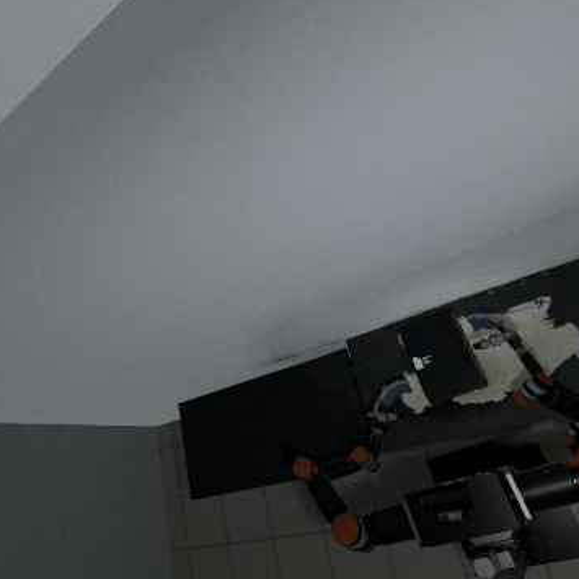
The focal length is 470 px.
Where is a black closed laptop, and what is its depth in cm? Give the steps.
Pixel: (450, 348)
Endpoints: (425, 316), (459, 396)
Size in pixels = √((459 - 425)² + (396 - 316)²) = 87 px
True size ≈ 39.8 cm
Distance from the camera = focal length × true size / size in pixels = 470 × 39.8 / 87 = 215.0 cm
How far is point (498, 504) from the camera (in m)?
1.548
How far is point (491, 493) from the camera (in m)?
1.565
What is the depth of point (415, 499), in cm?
169.9
